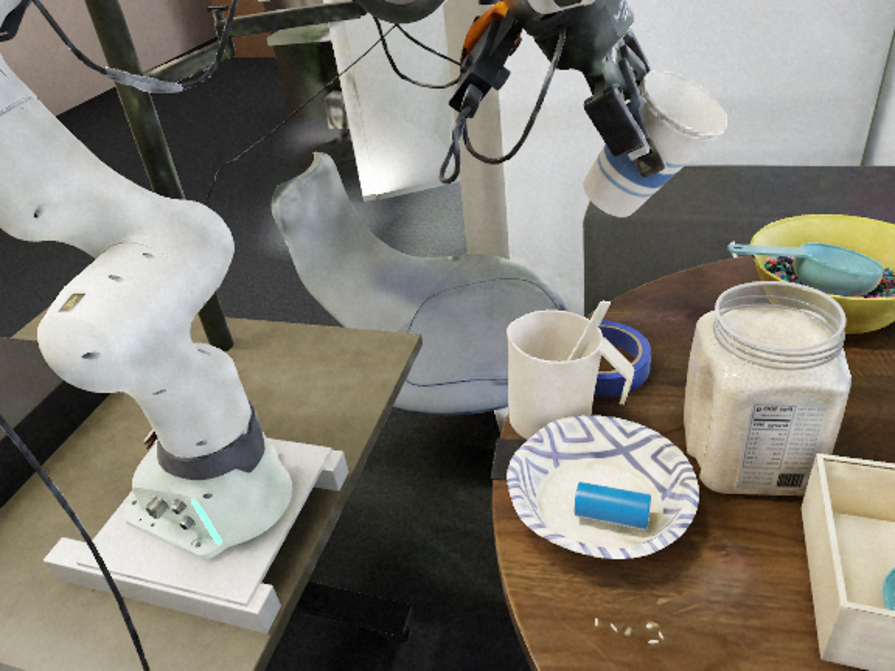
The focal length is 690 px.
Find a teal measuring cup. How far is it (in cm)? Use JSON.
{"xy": [818, 267], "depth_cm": 70.8}
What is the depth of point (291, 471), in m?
0.946
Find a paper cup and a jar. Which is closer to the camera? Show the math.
Paper cup: pixel (692, 109), depth ≈ 64.4 cm
Jar: pixel (790, 392), depth ≈ 50.0 cm
Compare the depths: 50.0 < 64.4
Closer to the camera: jar
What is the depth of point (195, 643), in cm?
81.3
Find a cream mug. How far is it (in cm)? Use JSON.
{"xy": [557, 379], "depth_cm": 59.5}
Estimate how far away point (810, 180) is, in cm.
163.1
